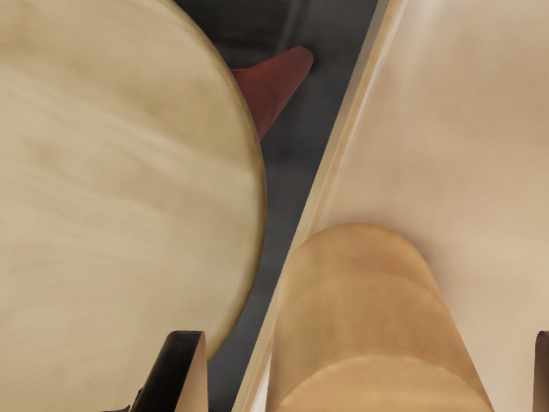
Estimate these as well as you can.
Depth-wise, how much farther is the surface at (289, 110) than the surface at (164, 158)?
0.676 m

Depth-wise, how much farther is the surface at (209, 270) than the light orange cylinder at pixel (356, 323)?
0.388 m

Depth-wise, how much farther is the surface at (237, 41) than the surface at (415, 392)?
1.037 m

Depth-wise, how much farther is the surface at (80, 314) than the surface at (528, 149)?
0.342 m

Compute the norm of the vector from the surface at (289, 110) to the light orange cylinder at pixel (356, 323).
1.060 m

